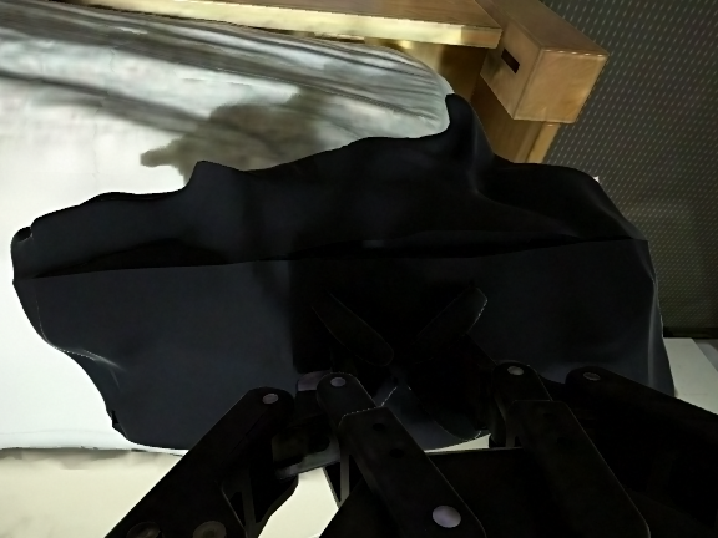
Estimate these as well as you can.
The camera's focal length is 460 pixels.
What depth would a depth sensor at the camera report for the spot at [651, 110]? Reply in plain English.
The distance between the lens and the spot at [651, 110] is 1.630m.
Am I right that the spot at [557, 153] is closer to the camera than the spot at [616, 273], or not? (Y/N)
N
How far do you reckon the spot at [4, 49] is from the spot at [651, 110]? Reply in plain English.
The spot at [4, 49] and the spot at [651, 110] are 1.872m apart.
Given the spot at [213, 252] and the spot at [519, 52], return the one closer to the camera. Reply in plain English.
In the comparison between the spot at [213, 252] and the spot at [519, 52], the closer to the camera is the spot at [213, 252].
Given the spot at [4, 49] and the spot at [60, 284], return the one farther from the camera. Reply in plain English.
Of the spot at [4, 49] and the spot at [60, 284], the one sitting further away is the spot at [4, 49].
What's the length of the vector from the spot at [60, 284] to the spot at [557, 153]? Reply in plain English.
In the real scene, the spot at [60, 284] and the spot at [557, 153] are separated by 1.813m, point to point.
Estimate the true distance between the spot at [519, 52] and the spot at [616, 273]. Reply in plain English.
The distance from the spot at [519, 52] to the spot at [616, 273] is 0.320m.
